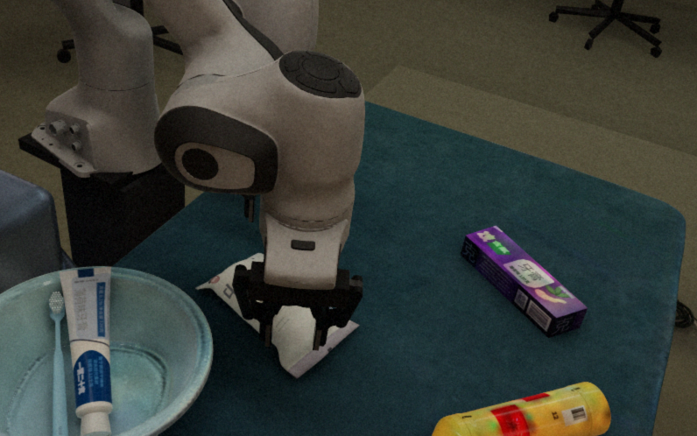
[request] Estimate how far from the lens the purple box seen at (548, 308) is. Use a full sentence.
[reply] The camera sees the purple box seen at (548, 308) at a depth of 38.2 inches.
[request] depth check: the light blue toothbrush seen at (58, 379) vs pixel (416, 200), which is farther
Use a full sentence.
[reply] Of the light blue toothbrush seen at (58, 379) and pixel (416, 200), the one sitting further away is pixel (416, 200).
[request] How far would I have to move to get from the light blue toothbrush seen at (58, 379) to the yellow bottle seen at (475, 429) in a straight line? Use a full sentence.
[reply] The vector from the light blue toothbrush seen at (58, 379) to the yellow bottle seen at (475, 429) has a length of 17.6 inches.
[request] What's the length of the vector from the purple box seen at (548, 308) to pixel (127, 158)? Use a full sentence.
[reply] The 3D distance between the purple box seen at (548, 308) and pixel (127, 158) comes to 26.1 inches.
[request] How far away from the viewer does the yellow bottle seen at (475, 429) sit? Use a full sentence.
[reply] The camera is separated from the yellow bottle seen at (475, 429) by 30.5 inches.
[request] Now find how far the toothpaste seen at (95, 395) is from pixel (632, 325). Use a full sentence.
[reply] The actual distance between pixel (632, 325) and the toothpaste seen at (95, 395) is close to 27.7 inches.
